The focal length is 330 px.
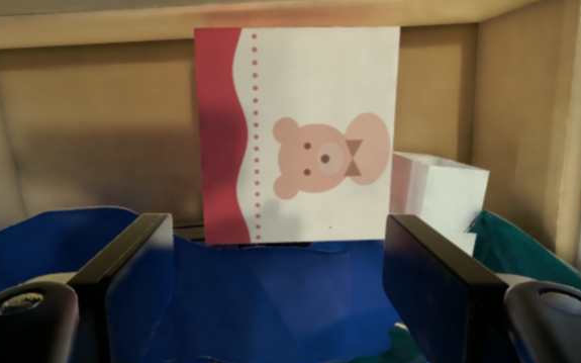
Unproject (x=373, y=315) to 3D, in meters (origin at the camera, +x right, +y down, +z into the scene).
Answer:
(0.053, 0.087, 0.226)

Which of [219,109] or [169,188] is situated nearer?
[219,109]

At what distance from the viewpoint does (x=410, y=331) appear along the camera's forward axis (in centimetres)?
7.7

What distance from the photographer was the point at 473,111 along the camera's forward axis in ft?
0.899

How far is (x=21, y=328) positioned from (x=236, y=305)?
19.6cm

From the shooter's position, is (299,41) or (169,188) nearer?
(299,41)

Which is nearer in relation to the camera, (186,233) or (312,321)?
(312,321)

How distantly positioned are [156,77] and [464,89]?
241 mm

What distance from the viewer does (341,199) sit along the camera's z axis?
8.27 inches

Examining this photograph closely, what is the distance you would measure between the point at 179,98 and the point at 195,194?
7.8 centimetres

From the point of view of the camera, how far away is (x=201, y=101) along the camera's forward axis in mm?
185

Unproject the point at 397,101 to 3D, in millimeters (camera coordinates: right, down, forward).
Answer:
(83, -64, 265)

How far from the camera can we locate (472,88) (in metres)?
0.269

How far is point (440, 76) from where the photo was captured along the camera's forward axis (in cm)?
26.4

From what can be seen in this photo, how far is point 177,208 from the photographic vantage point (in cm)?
26.7

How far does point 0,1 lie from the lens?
5.87 inches

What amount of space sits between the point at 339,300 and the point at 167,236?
0.169 metres
